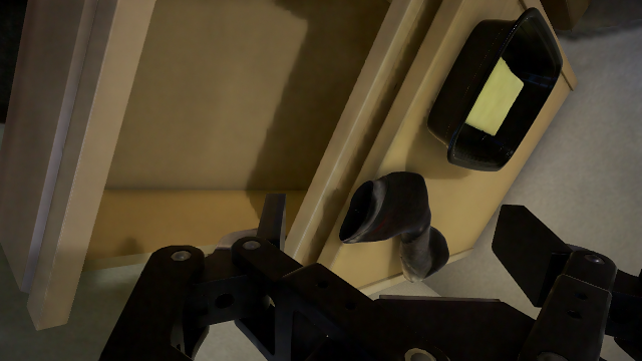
(1) Checking: how far is the black plastic tray at column 537, row 74 from my camera right now? I need it in centimetres. Number only.
Solution: 48.6
(2) Estimate the distance from the camera to the spot at column 383, row 140. I need it in centimetres. Number only.
Solution: 37.0
(3) What's the straight distance from the black plastic tray at column 537, row 74 over to the spot at column 582, row 331? I need it in centimetres. Number only.
Solution: 48.6
(4) Looking at this photo, is the spot at column 132, row 3 farther from the camera than the spot at column 218, row 281?
Solution: yep
